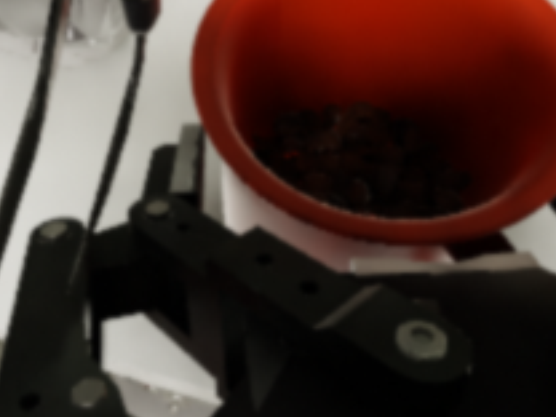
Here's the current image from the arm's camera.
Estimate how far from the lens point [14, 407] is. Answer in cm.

7.7 centimetres

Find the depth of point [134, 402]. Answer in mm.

659 millimetres

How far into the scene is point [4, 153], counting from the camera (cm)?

21.1 centimetres

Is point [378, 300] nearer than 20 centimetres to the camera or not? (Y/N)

Y

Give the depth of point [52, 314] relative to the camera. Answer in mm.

91 millimetres

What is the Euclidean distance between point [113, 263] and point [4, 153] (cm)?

12.6 centimetres

